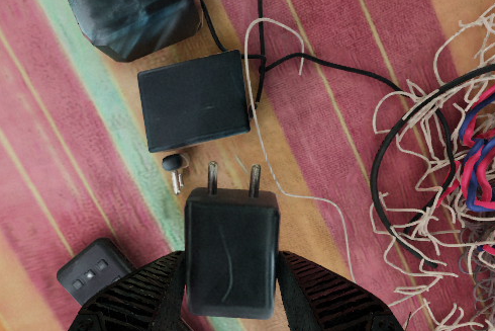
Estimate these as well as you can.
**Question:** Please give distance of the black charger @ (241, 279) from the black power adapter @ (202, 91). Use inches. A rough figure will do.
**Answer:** Looks like 4 inches.

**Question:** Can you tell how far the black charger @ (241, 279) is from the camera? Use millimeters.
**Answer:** 120 millimeters.

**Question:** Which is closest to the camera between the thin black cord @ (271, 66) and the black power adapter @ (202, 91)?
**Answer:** The closer one is the black power adapter.

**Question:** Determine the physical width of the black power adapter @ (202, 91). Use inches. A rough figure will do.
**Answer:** Around 2 inches, I'd say.

